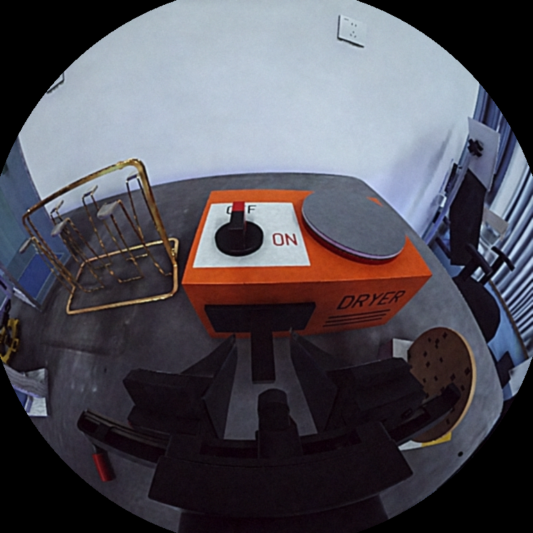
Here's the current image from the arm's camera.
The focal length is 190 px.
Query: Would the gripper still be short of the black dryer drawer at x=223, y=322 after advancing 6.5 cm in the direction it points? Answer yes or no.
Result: No.
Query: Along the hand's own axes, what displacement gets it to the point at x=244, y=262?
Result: Left 1.2 cm, up 5.0 cm, forward 2.5 cm.
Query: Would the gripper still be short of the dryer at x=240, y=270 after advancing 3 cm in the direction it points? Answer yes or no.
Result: No.
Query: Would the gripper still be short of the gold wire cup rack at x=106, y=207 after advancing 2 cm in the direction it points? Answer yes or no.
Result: Yes.
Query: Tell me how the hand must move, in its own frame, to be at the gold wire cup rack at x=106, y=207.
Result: Left 15.3 cm, up 10.5 cm, forward 4.2 cm.
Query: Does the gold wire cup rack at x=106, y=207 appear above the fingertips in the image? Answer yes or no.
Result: Yes.
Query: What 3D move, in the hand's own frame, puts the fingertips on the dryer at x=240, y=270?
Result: Left 1.5 cm, up 4.6 cm, forward 1.9 cm.
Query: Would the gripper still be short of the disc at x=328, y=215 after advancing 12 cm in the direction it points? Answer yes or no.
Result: No.
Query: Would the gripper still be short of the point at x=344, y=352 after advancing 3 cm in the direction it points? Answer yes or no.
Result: Yes.
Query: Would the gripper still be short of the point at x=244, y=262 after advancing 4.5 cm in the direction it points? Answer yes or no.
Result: No.
